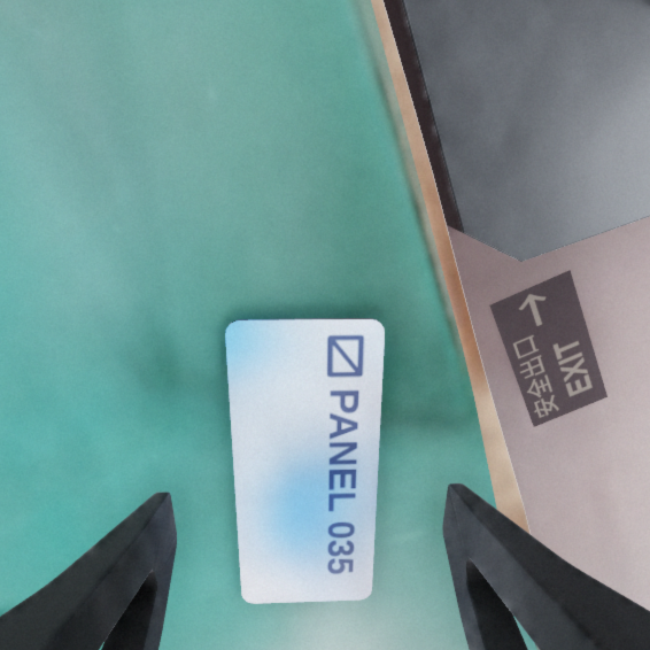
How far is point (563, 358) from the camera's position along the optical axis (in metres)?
0.939

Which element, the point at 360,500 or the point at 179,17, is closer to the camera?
the point at 179,17

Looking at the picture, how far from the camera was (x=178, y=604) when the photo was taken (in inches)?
5.41

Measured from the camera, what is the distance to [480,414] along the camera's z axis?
12.4 centimetres

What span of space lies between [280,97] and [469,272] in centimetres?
82.3

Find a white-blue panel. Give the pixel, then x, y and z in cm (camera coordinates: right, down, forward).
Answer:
(291, 438), at (-0.8, 2.7, 11.9)

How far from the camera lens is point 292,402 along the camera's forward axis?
11.5 centimetres

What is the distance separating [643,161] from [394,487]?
636mm

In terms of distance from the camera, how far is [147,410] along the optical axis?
11.7cm

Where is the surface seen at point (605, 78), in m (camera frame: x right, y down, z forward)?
(0.321, -0.283, 0.554)

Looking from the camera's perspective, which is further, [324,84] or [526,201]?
[526,201]

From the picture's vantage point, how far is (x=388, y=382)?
0.117 metres

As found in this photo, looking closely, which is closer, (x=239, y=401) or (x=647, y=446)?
(x=239, y=401)

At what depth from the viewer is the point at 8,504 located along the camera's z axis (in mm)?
124

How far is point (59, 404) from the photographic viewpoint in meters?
0.115

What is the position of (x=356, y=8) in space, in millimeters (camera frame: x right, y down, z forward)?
(6, -60, 91)

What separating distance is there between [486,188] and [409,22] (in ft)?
0.673

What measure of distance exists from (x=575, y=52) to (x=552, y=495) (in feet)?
2.834
